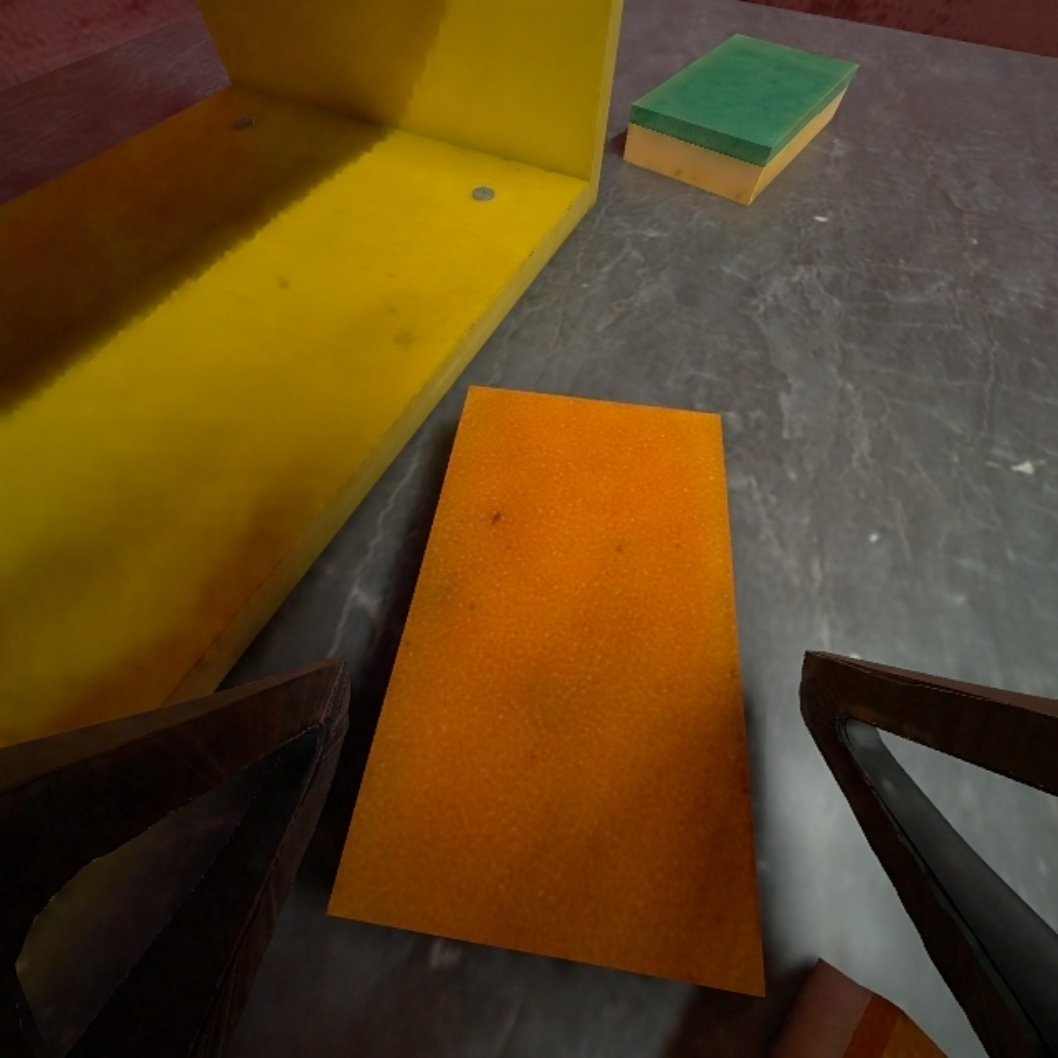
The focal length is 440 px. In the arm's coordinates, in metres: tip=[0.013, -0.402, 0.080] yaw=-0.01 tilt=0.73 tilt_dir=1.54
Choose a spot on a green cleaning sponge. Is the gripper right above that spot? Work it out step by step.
Green cleaning sponge: at (736, 146)
Going straight down, the gripper lands at: (568, 693)
Offset right in the picture: about 0.082 m
Offset up in the picture: about 0.223 m
Picture right, in the arm's axes = (cos(yaw), sin(yaw)) = (cos(-0.01), sin(-0.01)) = (1.000, -0.010)
Picture up, in the arm's axes = (-sin(yaw), cos(yaw)) = (0.010, 1.000)
Move = offset right * picture right + offset up * picture up = 0.082 * (1.000, -0.010) + 0.223 * (0.010, 1.000) = (0.084, 0.222) m
Target = tip + move = (0.013, -0.402) + (0.084, 0.222) = (0.097, -0.180) m
Distance to move = sqrt(0.084^2 + 0.222^2) = 0.237 m
Lined up (within 0.02 m)? 0.237 >= 0.02, so no
